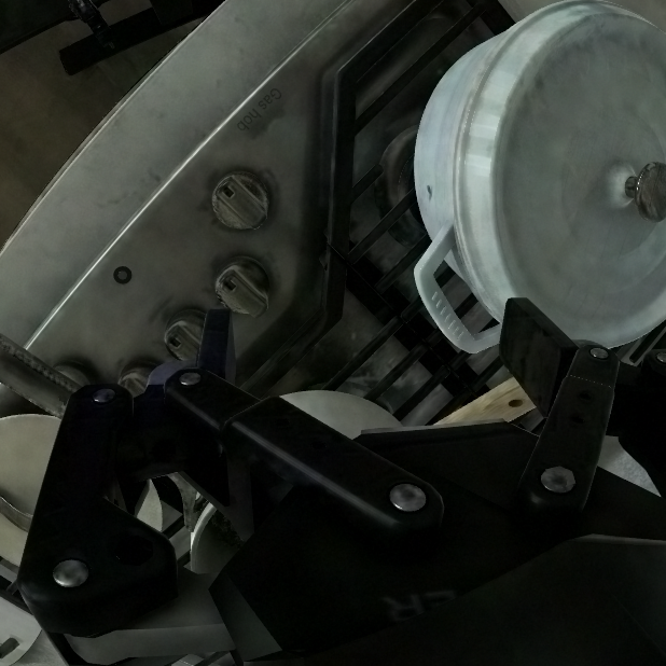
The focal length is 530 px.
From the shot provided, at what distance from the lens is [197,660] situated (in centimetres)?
60.8

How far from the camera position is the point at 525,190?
292 mm

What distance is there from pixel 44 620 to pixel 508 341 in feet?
0.486

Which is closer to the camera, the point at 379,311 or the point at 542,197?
the point at 542,197

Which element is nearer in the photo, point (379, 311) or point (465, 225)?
point (465, 225)

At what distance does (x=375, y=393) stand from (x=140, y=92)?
1.041 feet

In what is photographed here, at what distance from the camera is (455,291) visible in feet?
1.669

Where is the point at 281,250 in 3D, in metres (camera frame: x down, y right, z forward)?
(-0.068, -0.042, 0.433)

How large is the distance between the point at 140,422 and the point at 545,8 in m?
0.313

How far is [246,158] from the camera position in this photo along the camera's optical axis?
39.9 centimetres

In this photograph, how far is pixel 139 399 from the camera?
115 mm

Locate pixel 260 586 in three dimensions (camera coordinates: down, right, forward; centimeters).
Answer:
(3.6, -1.0, 6.9)

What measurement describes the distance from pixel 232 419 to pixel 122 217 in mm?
357

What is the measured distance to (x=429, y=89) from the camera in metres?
0.431

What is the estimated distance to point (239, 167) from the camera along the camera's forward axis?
400mm

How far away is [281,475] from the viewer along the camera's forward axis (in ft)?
0.288

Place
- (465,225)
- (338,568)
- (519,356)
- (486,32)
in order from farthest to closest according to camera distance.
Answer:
(486,32)
(465,225)
(519,356)
(338,568)
